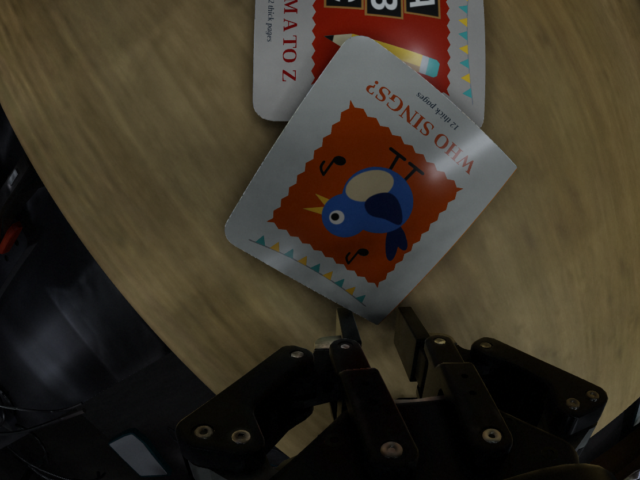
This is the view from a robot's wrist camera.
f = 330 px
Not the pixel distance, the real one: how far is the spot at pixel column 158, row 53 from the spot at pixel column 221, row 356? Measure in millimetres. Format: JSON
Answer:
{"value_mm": 165}
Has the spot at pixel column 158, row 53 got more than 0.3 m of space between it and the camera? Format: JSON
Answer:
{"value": false}
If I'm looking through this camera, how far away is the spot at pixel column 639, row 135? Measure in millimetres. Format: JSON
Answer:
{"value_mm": 138}
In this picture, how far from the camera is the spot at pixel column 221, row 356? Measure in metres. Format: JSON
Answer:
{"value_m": 0.179}
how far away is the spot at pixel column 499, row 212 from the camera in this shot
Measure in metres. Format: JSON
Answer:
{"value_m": 0.154}
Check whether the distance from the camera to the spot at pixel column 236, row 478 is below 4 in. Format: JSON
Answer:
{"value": true}
